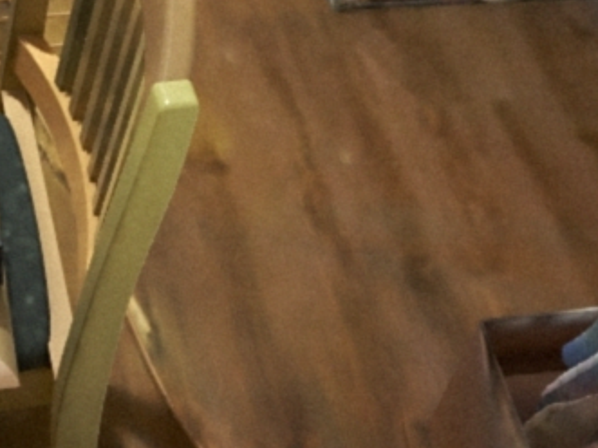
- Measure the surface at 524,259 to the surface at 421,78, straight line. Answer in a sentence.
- The real-world distance between the surface at 524,259 and the surface at 421,78 is approximately 0.43 m.
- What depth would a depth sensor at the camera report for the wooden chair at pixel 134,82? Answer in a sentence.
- The z-distance from the camera to the wooden chair at pixel 134,82 is 1.07 m.
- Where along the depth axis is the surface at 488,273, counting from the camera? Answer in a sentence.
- Measured from the camera, the surface at 488,273 is 1.99 m away.
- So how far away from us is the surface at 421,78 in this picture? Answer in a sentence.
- From where the picture was taken, the surface at 421,78 is about 2.27 m away.
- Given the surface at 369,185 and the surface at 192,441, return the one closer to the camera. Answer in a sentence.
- In the depth comparison of the surface at 369,185 and the surface at 192,441, the closer one is the surface at 192,441.
